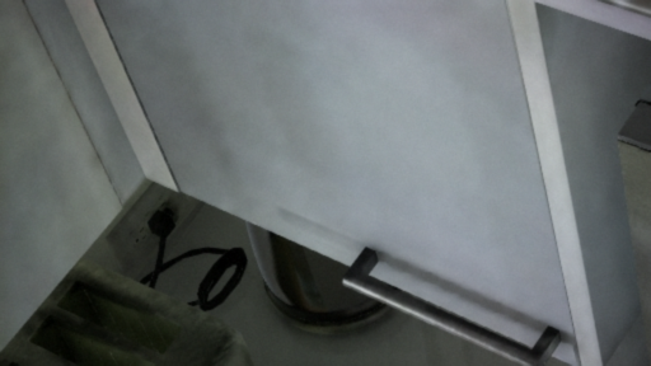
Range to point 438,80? Around 1.22 meters
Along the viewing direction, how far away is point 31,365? Around 1.90 meters
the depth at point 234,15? Around 1.32 meters
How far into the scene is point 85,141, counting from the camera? Around 1.54 meters
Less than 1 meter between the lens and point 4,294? Nope
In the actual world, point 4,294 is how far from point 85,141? Around 0.14 meters
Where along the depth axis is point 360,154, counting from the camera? Around 1.36 meters
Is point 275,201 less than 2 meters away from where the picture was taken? Yep
